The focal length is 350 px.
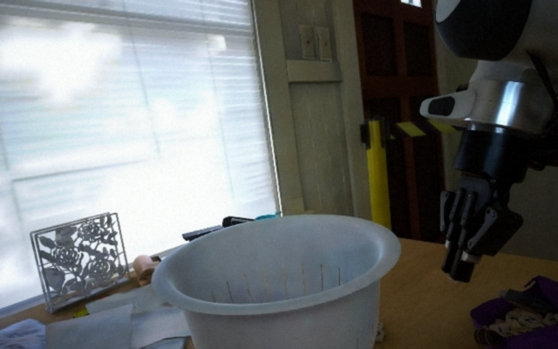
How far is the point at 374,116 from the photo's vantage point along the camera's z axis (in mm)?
1639

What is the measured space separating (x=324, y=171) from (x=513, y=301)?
3.815ft

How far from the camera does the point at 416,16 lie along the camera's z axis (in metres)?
1.901

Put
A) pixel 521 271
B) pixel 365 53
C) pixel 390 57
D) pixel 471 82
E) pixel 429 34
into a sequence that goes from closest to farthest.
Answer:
pixel 471 82 → pixel 521 271 → pixel 365 53 → pixel 390 57 → pixel 429 34

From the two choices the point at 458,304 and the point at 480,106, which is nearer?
the point at 480,106

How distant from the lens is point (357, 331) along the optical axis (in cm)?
31.5

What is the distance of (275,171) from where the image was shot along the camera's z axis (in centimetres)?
118.9

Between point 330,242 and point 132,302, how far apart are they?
382 millimetres

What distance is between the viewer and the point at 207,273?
448mm

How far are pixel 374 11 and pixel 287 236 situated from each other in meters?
1.471

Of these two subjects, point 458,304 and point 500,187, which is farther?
point 458,304

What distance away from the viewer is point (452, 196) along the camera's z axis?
45.6 cm

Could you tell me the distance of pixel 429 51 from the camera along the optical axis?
6.646 ft

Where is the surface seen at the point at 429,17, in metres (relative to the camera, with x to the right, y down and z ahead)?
(0.871, -0.906, 2.010)

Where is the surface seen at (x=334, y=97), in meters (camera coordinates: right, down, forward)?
(0.227, -0.316, 1.421)

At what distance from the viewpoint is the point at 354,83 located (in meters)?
1.484

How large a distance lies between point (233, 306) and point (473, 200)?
0.295 m
